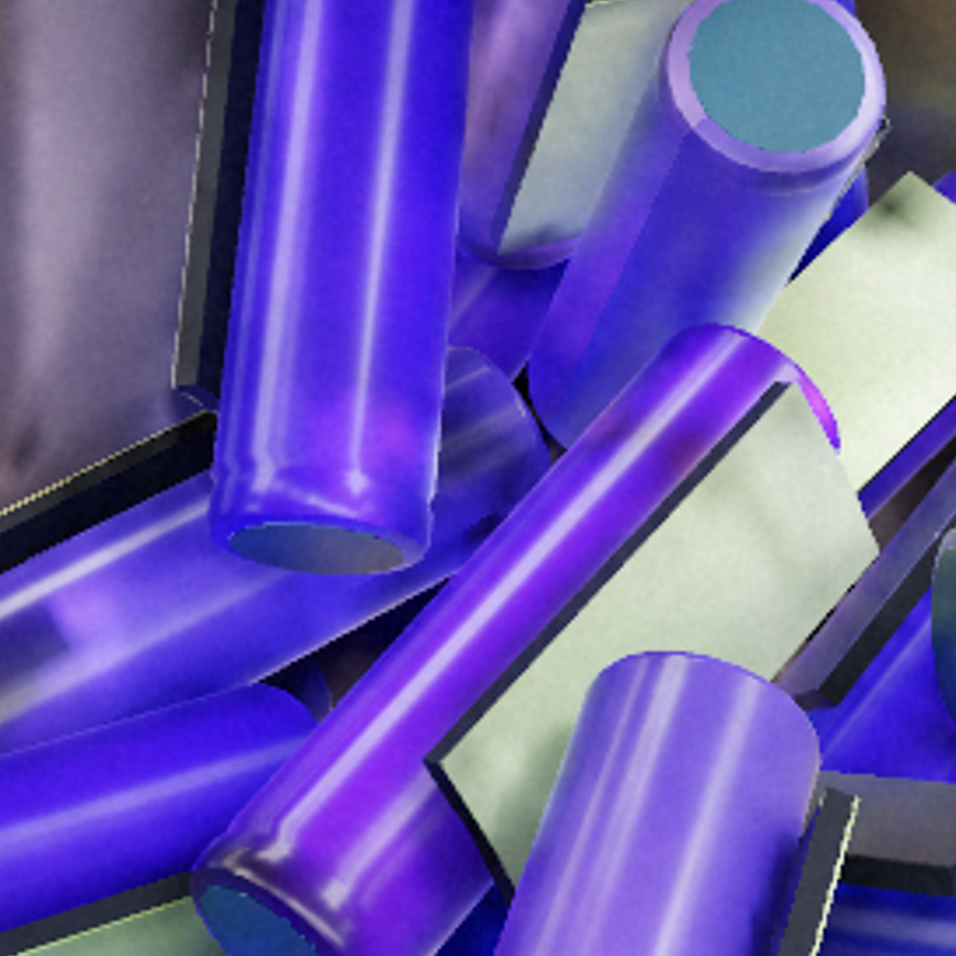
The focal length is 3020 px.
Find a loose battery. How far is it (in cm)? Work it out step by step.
Pixel: (337, 152)
Endpoints: (196, 168), (457, 191)
Span in the image = sqrt((457 - 196)^2 + (191 - 168)^2) = 262 px
Actual span ≈ 2.3 cm
Distance from the camera = focal length * actual span / span in the image = 3020 * 2.3 / 262 = 26.5 cm
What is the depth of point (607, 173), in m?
0.268
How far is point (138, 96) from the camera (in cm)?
27.3
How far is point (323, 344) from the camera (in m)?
0.247
